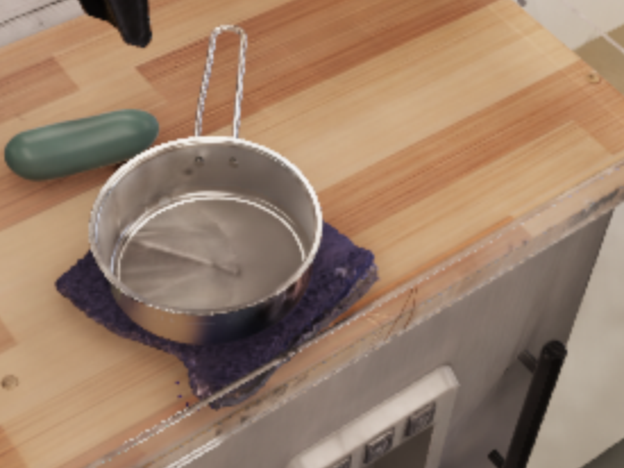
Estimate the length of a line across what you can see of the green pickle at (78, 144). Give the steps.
Actual size ≈ 7.1 cm
Edge pixels: (5, 163), (158, 125)
Size in pixels = √((158 − 5)² + (163 − 125)²) = 158 px
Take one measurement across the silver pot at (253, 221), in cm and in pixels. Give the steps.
Actual size ≈ 9.2 cm
Edge pixels: (90, 244), (286, 159)
Size in pixels = √((286 − 90)² + (244 − 159)²) = 214 px
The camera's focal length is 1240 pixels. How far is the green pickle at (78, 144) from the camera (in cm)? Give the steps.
Depth = focal length × actual size / size in pixels = 1240 × 7.1 / 158 = 55.7 cm
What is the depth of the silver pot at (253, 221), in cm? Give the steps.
Depth = focal length × actual size / size in pixels = 1240 × 9.2 / 214 = 53.3 cm
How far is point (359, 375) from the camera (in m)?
0.617
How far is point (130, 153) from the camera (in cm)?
57.6
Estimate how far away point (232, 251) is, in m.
0.542
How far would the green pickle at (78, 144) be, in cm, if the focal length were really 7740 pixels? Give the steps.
Depth = focal length × actual size / size in pixels = 7740 × 7.1 / 158 = 347.8 cm
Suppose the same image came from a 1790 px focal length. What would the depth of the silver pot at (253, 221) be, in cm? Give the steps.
Depth = focal length × actual size / size in pixels = 1790 × 9.2 / 214 = 77.0 cm
